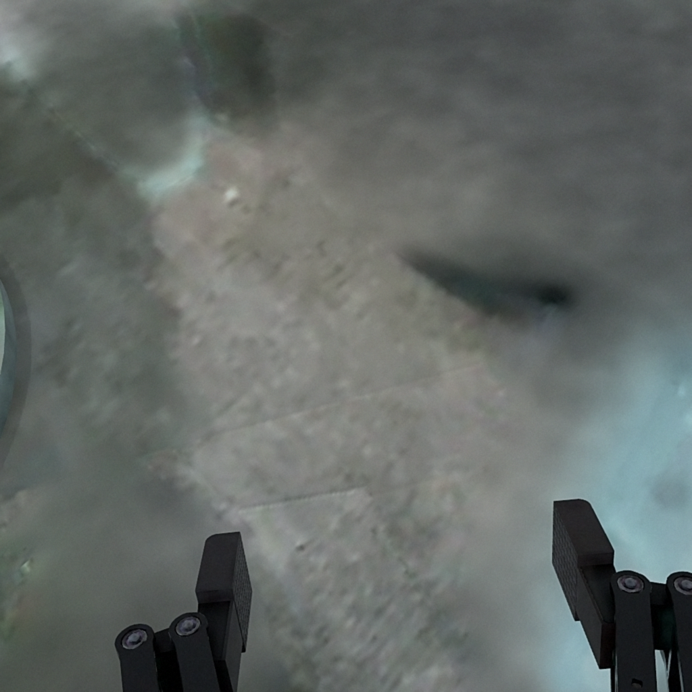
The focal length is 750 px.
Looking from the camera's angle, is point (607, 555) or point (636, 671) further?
point (607, 555)

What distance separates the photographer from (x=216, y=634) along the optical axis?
148 mm

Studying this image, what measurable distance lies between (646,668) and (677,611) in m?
0.01

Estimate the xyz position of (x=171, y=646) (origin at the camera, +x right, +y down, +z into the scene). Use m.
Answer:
(-0.034, 0.058, 0.146)

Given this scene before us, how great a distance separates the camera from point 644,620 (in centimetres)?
13.7

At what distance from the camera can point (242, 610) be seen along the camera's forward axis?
16.3cm

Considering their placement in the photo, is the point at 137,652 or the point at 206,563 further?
the point at 206,563

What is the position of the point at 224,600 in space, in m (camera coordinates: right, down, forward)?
(-0.025, 0.052, 0.156)

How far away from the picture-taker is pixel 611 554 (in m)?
0.15

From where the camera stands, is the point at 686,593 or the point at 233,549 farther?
the point at 233,549

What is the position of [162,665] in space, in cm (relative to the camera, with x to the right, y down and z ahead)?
(-3.6, 6.2, 14.6)

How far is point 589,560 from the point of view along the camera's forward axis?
0.504ft

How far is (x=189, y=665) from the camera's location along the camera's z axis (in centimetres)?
13.8

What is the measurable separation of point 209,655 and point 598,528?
0.273ft

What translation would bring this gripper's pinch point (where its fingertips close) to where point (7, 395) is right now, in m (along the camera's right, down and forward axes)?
(-0.118, -0.032, 0.063)

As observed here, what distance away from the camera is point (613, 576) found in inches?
5.79

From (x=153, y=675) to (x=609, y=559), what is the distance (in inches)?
3.61

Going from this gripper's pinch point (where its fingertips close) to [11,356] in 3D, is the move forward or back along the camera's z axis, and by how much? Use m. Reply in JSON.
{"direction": "forward", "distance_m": 0.070}

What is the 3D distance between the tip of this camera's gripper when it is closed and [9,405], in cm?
13.7

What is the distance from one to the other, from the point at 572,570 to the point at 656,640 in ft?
0.07

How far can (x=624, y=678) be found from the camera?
12.6cm

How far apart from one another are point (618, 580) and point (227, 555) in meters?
0.08

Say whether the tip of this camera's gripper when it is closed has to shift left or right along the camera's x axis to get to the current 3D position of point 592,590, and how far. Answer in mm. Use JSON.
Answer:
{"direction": "right", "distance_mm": 36}

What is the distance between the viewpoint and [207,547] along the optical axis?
16.7 centimetres

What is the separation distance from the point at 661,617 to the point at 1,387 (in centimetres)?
19.1
